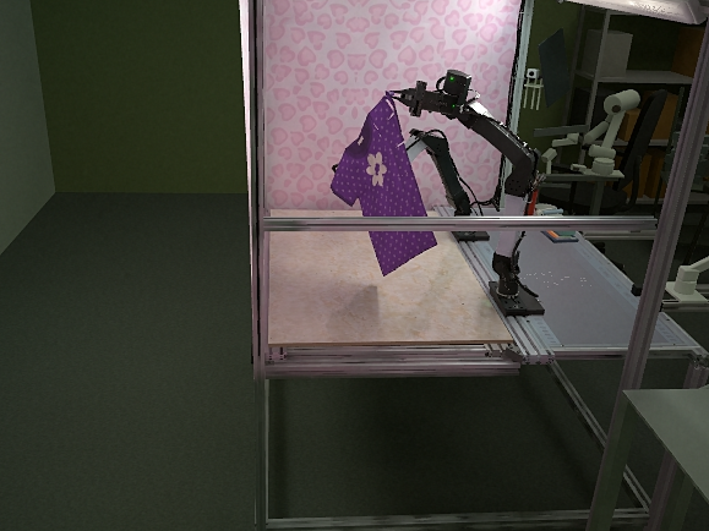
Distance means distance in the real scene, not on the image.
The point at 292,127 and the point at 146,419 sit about 133 cm from each other.
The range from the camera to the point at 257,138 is 169 cm.
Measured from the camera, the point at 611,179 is 372 cm away.
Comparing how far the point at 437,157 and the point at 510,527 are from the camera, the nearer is the point at 510,527.
